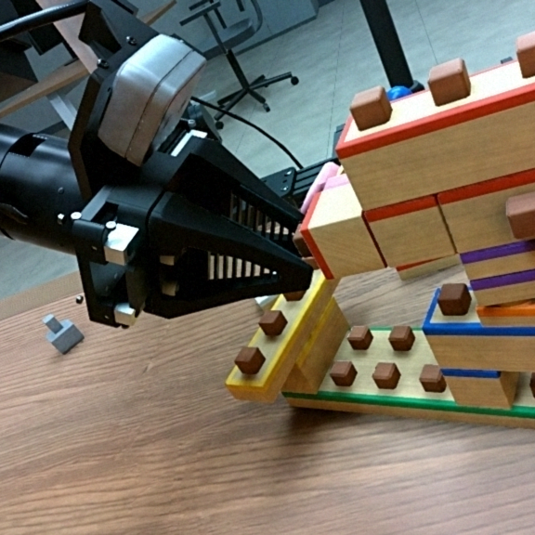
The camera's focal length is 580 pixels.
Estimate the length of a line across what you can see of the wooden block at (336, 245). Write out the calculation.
True span ≈ 4.4 cm
Opposite edges: (314, 193), (350, 275)
Apparent span = sqrt((350 - 314)^2 + (275 - 193)^2) = 90 px
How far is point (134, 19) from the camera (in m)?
0.248
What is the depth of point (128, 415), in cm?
48.5
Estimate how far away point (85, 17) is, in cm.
24.4
